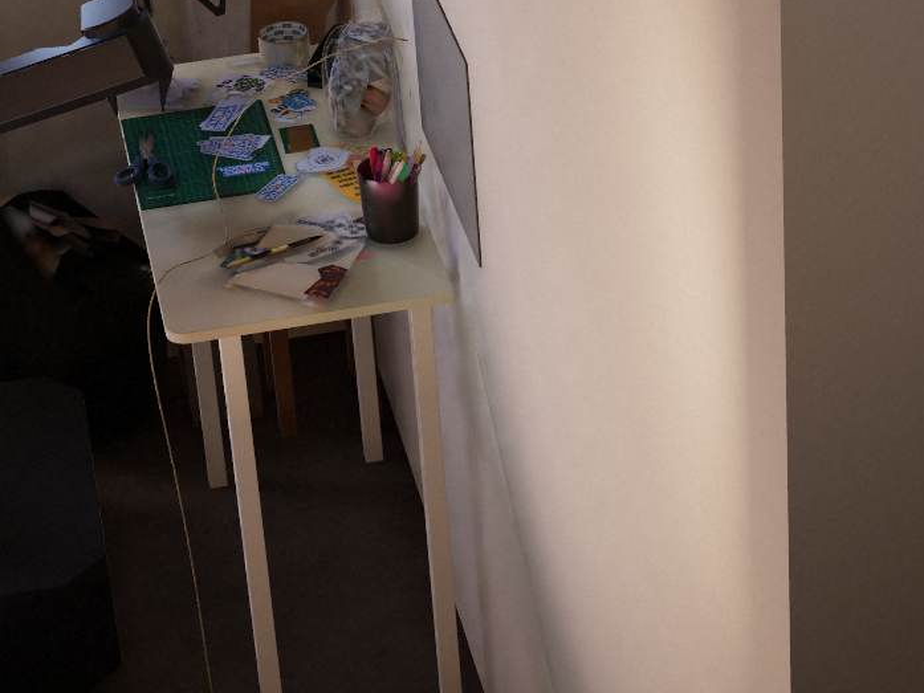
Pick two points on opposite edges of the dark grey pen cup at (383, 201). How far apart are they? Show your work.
Actual size ≈ 8.2 cm
Edge pixels: (360, 202), (418, 200)
Size in the image = √((418 - 360)² + (202 - 200)²) = 58 px
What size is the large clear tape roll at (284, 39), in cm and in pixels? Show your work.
Actual size ≈ 8.1 cm
Edge pixels: (258, 44), (309, 44)
Size in the image = 309 - 258 = 51 px
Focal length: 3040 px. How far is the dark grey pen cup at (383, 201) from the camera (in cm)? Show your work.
Depth = focal length × actual size / size in the image = 3040 × 8.2 / 58 = 429.8 cm
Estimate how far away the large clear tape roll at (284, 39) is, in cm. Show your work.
Depth = focal length × actual size / size in the image = 3040 × 8.1 / 51 = 482.8 cm
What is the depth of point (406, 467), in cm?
520.6
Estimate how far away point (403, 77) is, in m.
4.519
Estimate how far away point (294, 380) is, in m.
5.471
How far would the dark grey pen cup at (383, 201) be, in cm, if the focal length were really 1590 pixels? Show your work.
Depth = focal length × actual size / size in the image = 1590 × 8.2 / 58 = 224.8 cm
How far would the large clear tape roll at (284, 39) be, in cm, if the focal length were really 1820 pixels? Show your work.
Depth = focal length × actual size / size in the image = 1820 × 8.1 / 51 = 289.1 cm
